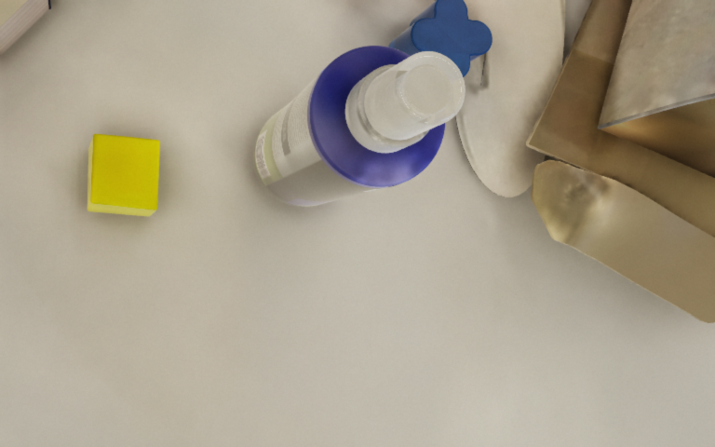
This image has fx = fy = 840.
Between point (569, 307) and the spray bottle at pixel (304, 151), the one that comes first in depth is the spray bottle at pixel (304, 151).
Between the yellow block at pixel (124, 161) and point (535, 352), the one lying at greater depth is point (535, 352).
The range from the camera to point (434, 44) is 41.0 cm.
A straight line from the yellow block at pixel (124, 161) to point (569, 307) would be 25.2 cm long.
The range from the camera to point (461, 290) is 45.2 cm.
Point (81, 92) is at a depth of 40.3 cm.
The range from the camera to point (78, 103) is 40.2 cm.
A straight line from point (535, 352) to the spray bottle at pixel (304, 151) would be 21.4 cm long.
